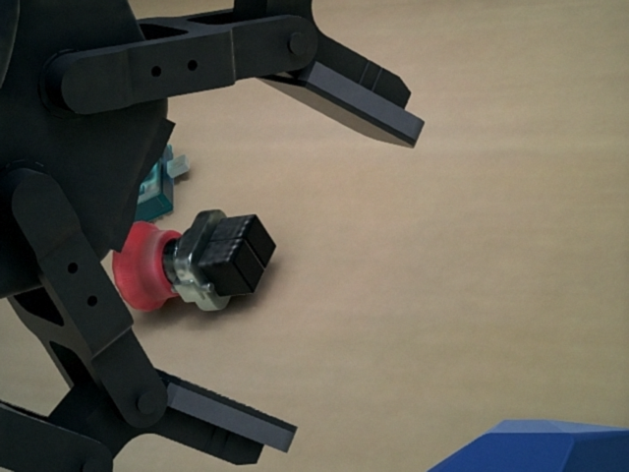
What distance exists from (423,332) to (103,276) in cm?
41.6

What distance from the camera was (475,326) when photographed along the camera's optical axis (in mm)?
891

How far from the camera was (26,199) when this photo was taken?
483 mm

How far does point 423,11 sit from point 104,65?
608 mm

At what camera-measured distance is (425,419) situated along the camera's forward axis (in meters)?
0.87

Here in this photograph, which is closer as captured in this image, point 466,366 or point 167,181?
point 466,366

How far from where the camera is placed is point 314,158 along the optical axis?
40.92 inches

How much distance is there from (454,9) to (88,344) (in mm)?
596

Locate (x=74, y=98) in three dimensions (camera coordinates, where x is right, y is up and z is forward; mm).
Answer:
(-50, 29, 485)

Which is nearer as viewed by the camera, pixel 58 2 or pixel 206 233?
pixel 58 2

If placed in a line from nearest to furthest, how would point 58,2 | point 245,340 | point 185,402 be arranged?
point 58,2, point 185,402, point 245,340

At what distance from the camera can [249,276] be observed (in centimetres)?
96.9

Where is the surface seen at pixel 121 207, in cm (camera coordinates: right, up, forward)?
(-4.2, 0.6, 50.6)

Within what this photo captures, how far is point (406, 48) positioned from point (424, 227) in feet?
0.45

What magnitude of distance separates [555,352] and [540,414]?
0.100ft

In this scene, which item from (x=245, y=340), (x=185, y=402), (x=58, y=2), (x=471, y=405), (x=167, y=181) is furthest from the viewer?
(x=167, y=181)

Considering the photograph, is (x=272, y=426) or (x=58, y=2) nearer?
(x=58, y=2)

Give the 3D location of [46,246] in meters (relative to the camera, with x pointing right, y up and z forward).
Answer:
(-0.056, -0.002, 0.488)

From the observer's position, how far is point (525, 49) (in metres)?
1.02

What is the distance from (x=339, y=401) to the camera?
90.1cm

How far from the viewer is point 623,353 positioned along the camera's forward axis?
0.84m

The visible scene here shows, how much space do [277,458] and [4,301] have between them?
239 millimetres

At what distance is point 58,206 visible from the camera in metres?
0.49
